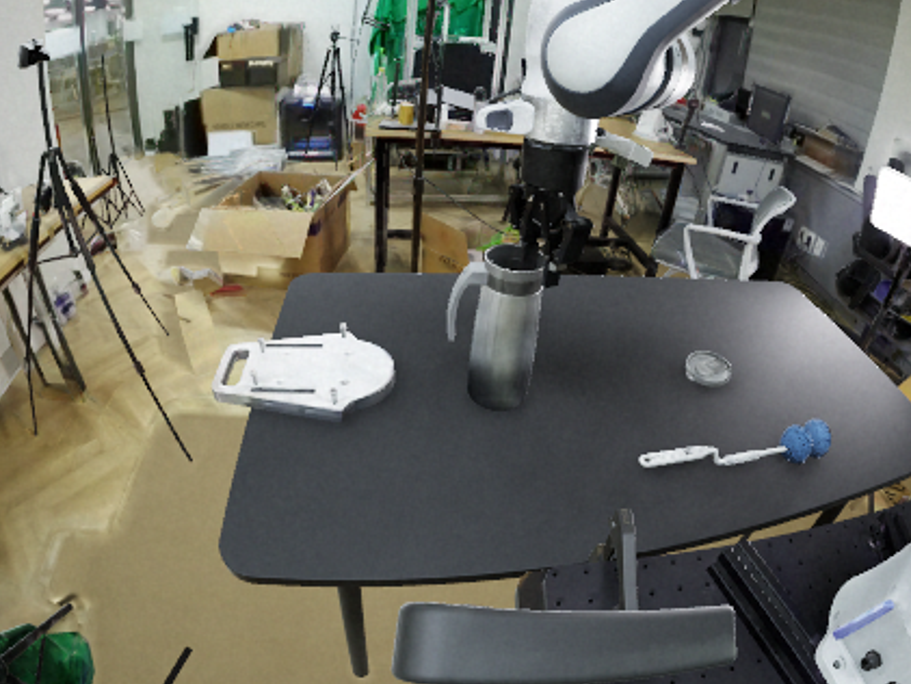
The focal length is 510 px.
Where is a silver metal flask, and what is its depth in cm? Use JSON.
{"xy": [505, 321], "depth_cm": 65.5}
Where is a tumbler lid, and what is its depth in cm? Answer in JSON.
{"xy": [702, 360], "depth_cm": 87.7}
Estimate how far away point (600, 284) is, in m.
1.105
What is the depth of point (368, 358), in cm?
77.4
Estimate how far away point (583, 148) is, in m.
0.531
